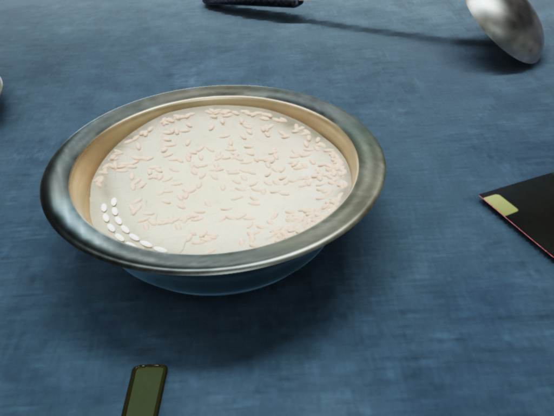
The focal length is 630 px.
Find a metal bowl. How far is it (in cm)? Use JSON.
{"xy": [258, 271], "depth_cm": 22.4}
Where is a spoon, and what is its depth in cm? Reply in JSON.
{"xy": [146, 401], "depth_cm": 20.2}
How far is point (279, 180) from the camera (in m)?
0.266
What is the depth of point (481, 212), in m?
0.283
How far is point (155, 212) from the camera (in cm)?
25.2
